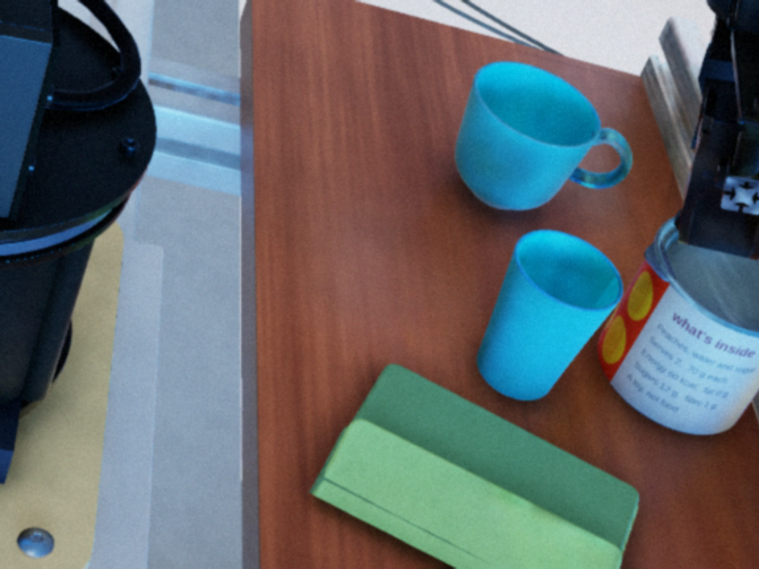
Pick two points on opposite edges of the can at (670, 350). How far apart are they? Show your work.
Actual size: about 6.2 cm
Edges: (608, 320), (756, 393)
Size in the image = sqrt((756 - 608)^2 + (393 - 320)^2) = 165 px
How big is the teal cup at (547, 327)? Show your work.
Actual size: about 6.2 cm
Edges: (522, 400), (580, 238)
Size in the image = sqrt((580 - 522)^2 + (400 - 238)^2) = 172 px
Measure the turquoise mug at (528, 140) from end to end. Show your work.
Actual size: about 7.2 cm
Edges: (461, 122), (629, 169)
Size in the image = sqrt((629 - 461)^2 + (169 - 122)^2) = 174 px
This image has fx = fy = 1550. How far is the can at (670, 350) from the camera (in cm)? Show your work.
Distance from the camera = focal length * actual size / size in the image = 1550 * 6.2 / 165 = 58.2 cm
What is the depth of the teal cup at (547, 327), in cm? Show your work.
Distance from the camera = focal length * actual size / size in the image = 1550 * 6.2 / 172 = 55.9 cm
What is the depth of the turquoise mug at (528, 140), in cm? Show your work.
Distance from the camera = focal length * actual size / size in the image = 1550 * 7.2 / 174 = 64.1 cm
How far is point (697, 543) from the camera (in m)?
0.544
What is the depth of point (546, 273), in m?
0.565
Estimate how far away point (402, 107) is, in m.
0.677
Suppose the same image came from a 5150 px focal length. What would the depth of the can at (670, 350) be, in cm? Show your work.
Distance from the camera = focal length * actual size / size in the image = 5150 * 6.2 / 165 = 193.5 cm
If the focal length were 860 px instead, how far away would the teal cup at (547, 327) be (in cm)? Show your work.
Distance from the camera = focal length * actual size / size in the image = 860 * 6.2 / 172 = 31.0 cm
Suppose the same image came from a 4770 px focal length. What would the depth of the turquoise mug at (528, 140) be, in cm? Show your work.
Distance from the camera = focal length * actual size / size in the image = 4770 * 7.2 / 174 = 197.4 cm
